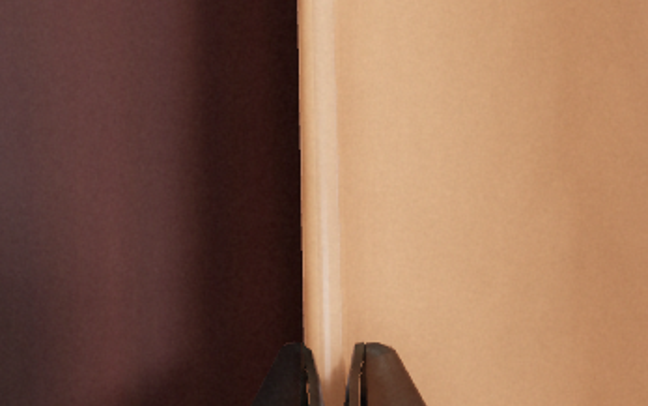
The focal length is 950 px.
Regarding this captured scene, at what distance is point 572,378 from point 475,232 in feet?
0.079

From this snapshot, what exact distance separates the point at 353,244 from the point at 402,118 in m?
0.018

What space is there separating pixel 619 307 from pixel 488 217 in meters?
0.025

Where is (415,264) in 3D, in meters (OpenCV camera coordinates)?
(0.012, 0.008, 0.120)

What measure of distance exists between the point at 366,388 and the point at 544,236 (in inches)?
1.99

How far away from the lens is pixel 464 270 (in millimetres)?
123

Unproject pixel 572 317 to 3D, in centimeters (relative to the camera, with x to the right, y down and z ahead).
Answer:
(3.4, 1.5, 13.0)

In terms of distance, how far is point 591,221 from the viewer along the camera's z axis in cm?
13.5

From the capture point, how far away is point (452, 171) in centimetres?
12.5

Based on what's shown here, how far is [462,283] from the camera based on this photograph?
0.123 m

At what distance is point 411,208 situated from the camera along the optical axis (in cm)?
12.1

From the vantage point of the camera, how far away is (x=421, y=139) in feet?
0.405

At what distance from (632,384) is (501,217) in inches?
1.21

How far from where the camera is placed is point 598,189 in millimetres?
137

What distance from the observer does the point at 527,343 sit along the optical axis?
12.6 centimetres

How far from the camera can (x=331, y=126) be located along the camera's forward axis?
4.00 inches

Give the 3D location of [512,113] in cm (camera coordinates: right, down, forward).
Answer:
(2.6, -1.2, 13.2)
